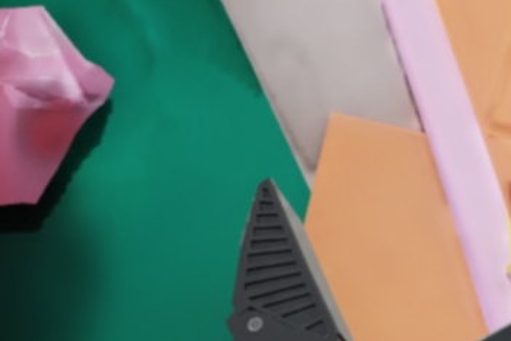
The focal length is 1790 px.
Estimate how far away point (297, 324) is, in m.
0.526
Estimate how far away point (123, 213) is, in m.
0.716
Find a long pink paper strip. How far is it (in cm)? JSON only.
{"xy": [470, 162], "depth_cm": 69.4}
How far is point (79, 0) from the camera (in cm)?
74.3
